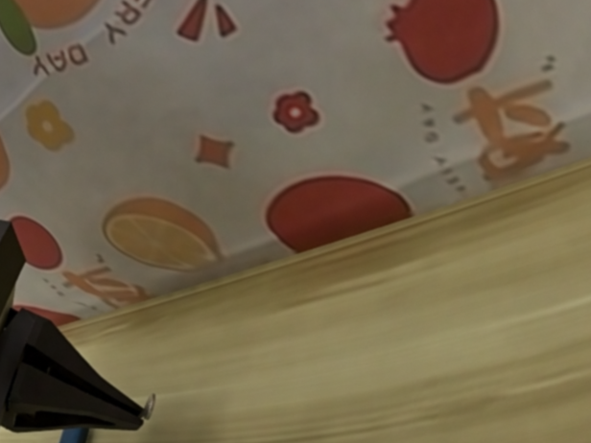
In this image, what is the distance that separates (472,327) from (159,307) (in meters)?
0.29

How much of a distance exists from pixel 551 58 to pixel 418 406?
0.723 feet

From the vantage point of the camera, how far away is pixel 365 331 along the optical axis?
0.943 ft

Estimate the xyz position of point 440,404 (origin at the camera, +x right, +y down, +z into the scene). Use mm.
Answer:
(71, 91, 222)

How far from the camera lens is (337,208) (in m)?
0.35

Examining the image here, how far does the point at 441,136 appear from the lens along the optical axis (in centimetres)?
31.0

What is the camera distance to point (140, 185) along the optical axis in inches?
13.91

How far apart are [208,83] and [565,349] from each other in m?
0.25

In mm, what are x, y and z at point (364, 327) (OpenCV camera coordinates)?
(41, 65, 290)

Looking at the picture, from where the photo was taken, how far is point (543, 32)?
0.25m

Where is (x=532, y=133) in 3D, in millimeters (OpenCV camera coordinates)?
(159, -59, 297)

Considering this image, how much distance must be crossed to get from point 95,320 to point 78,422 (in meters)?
0.26

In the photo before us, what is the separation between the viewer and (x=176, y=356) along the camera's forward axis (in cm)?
36.8

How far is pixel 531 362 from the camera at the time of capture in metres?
0.21

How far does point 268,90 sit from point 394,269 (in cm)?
14.1

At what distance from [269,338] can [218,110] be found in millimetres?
156

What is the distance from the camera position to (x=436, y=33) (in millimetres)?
265

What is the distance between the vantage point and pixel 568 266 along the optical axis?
9.39 inches
